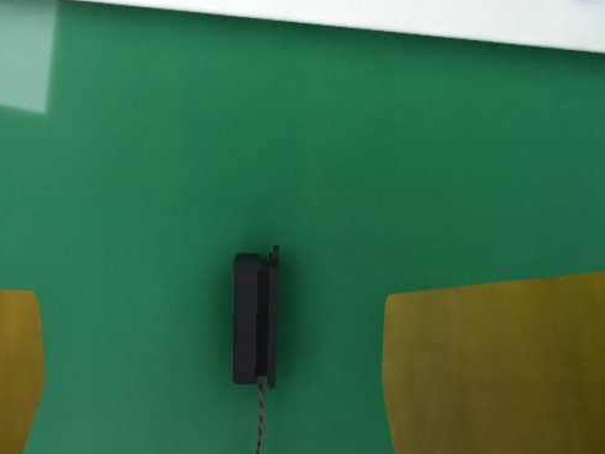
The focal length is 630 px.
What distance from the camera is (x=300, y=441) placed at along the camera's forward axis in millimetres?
149

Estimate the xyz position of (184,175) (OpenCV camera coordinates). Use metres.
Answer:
(-0.024, -0.011, 0.127)

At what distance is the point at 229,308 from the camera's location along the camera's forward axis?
13.7 centimetres

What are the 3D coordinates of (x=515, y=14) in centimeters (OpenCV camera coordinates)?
(3.8, -3.9, 11.4)

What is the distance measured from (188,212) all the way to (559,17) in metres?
0.080

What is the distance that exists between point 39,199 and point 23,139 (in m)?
0.013

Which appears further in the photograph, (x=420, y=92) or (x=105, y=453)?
(x=105, y=453)

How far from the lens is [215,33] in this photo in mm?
118

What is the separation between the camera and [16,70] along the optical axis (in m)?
0.118

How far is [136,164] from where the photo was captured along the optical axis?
12.5cm

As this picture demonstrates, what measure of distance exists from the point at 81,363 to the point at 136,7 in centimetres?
7.8

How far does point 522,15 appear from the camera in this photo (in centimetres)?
11.4

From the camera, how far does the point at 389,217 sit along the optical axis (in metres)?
0.132

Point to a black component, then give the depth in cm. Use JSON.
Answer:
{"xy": [247, 310], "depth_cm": 12.7}

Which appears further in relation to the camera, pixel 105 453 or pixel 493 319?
pixel 105 453

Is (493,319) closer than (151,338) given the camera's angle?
Yes

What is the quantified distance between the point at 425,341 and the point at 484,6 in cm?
7.3

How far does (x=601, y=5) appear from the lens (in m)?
0.115
